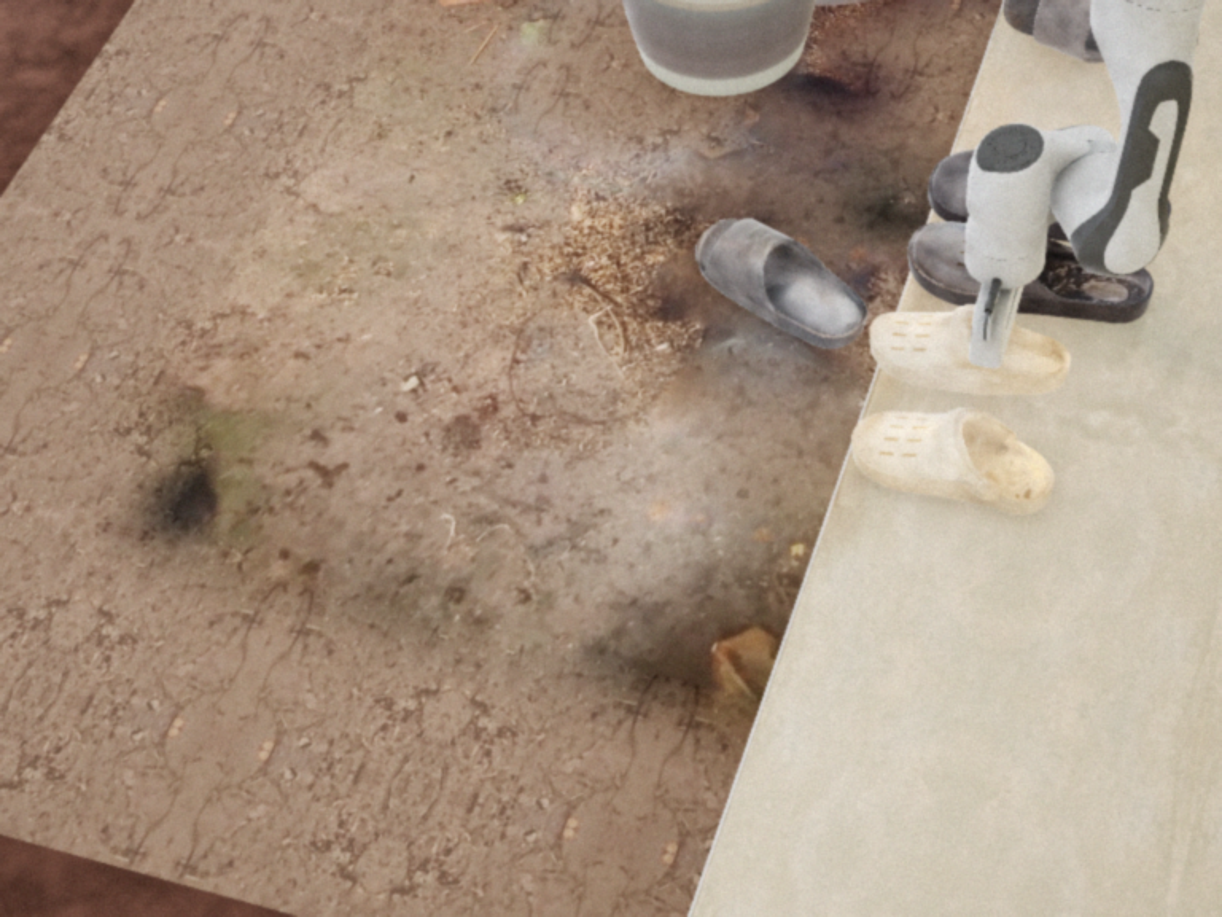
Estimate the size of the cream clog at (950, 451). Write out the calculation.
True size: about 22.7 cm
Edges: (853, 432), (1053, 473)
Size in pixels = sqrt((1053 - 853)^2 + (473 - 432)^2) = 204 px
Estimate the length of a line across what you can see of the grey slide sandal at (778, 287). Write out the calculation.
True size: about 10.8 cm
Edges: (762, 316), (803, 245)
Size in pixels = sqrt((803 - 762)^2 + (316 - 245)^2) = 82 px
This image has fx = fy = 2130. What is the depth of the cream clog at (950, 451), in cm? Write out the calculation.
Distance from the camera = focal length * true size / size in pixels = 2130 * 22.7 / 204 = 237.0 cm
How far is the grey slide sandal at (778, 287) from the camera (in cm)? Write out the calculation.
Distance from the camera = focal length * true size / size in pixels = 2130 * 10.8 / 82 = 280.5 cm
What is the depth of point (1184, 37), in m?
2.10
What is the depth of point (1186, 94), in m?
2.12
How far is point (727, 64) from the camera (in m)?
2.97
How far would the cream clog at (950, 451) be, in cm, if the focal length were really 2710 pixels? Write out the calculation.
Distance from the camera = focal length * true size / size in pixels = 2710 * 22.7 / 204 = 301.6 cm
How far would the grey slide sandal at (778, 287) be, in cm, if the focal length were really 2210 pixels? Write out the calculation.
Distance from the camera = focal length * true size / size in pixels = 2210 * 10.8 / 82 = 291.1 cm
